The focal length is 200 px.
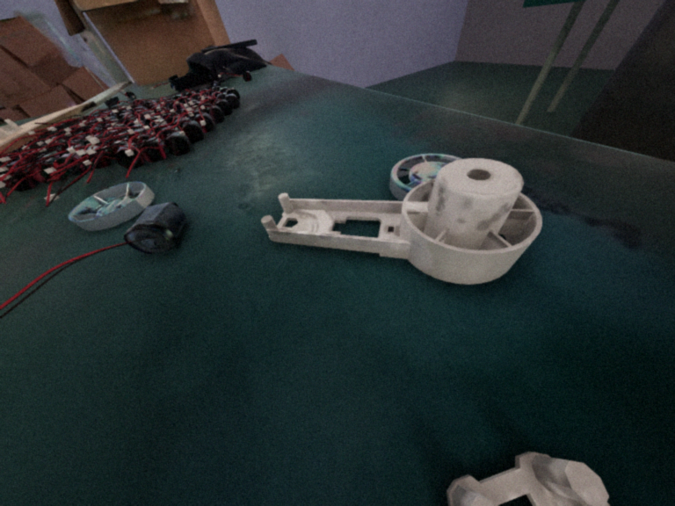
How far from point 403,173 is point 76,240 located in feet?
0.584

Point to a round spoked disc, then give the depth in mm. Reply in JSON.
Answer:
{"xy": [120, 198], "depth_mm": 127}

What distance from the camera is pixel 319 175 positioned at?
4.77 inches

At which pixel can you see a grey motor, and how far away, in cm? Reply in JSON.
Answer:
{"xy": [148, 234], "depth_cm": 8.5}

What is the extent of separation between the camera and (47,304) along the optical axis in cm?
8.0

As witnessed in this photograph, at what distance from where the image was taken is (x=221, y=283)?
0.077 metres

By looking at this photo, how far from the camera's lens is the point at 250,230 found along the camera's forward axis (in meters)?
0.095

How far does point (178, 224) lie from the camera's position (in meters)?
0.097

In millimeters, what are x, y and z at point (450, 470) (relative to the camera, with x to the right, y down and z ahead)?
(22, 43, 39)

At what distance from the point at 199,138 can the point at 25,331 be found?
0.182 metres

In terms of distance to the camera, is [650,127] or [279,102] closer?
[650,127]

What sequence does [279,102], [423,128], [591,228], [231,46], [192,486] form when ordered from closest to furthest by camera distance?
[192,486] → [591,228] → [423,128] → [279,102] → [231,46]

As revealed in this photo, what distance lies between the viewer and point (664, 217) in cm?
7.2

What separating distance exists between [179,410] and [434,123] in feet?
0.675

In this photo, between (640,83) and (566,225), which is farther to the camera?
(640,83)

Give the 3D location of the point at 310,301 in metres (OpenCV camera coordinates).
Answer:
(-0.009, 0.016, 0.067)

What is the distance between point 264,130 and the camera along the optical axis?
0.189 metres

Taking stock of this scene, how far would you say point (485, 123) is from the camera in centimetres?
14.0

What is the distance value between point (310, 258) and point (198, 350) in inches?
1.81
